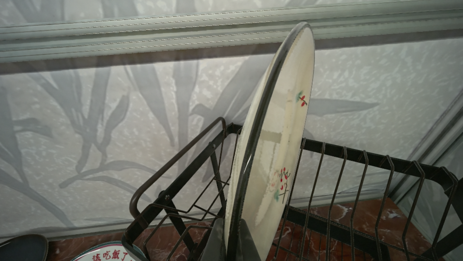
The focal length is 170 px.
Along the gripper's pointing direction, would the black dish rack seen at (382, 161) lie beyond a 5.3 cm advance?
Answer:
yep
Compute the lateral displacement of the black dish rack seen at (382, 161) from the center of the fingertips. Report lengths in cm. Leave out the unit. Count right as positive.
Answer:
18.1
